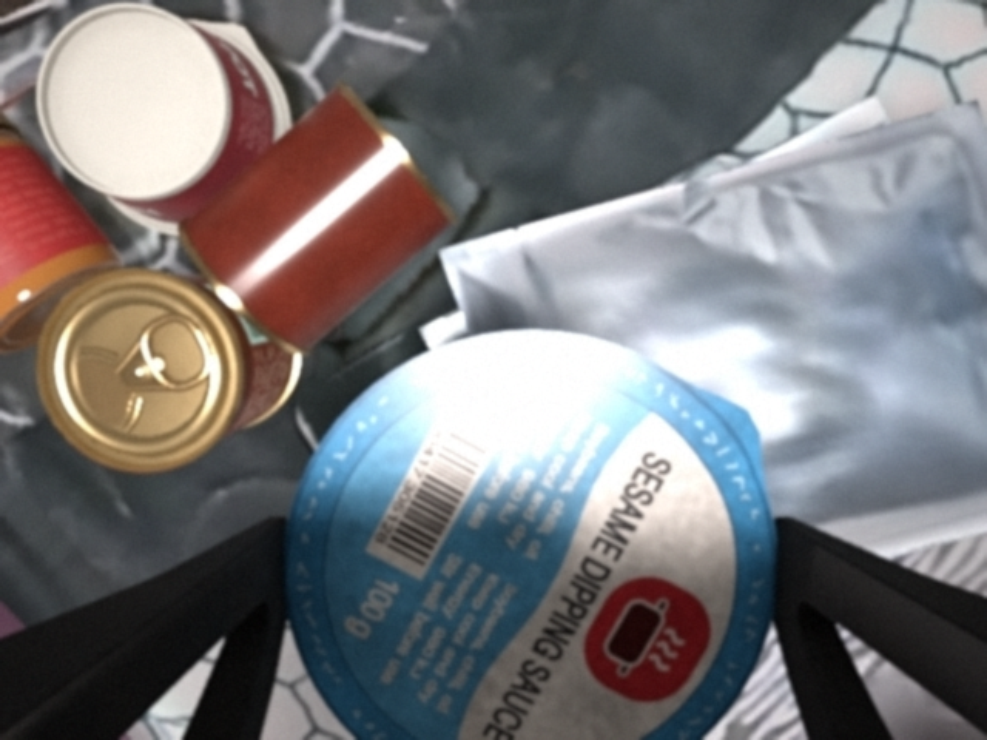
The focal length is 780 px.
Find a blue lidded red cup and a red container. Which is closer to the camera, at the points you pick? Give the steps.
Blue lidded red cup: pixel (511, 498), depth ≈ 12.8 cm
Red container: pixel (198, 423), depth ≈ 21.0 cm
Depths: 12.8 < 21.0
Closer: blue lidded red cup
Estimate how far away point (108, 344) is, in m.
0.21
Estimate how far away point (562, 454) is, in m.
0.13
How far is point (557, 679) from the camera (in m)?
0.13
